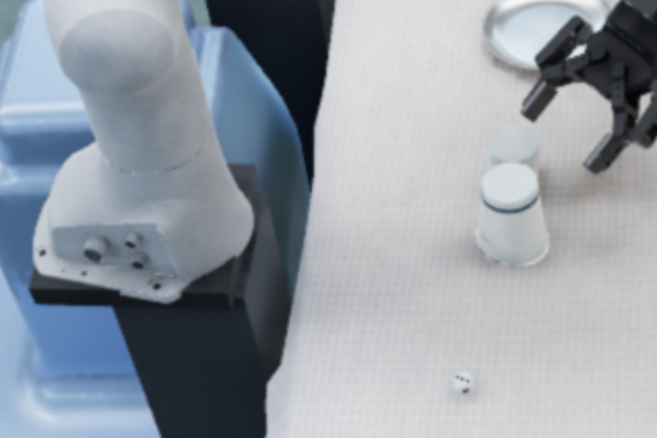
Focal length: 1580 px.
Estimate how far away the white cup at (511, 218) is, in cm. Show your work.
True size ≈ 10.2 cm
Edge pixels: (511, 161), (511, 266)
Size in the image = 266 - 161 = 105 px
Distance = focal length × true size / size in the image = 1580 × 10.2 / 105 = 153.5 cm
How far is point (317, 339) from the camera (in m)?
1.508
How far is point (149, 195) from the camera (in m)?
1.474
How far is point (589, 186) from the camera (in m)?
1.577
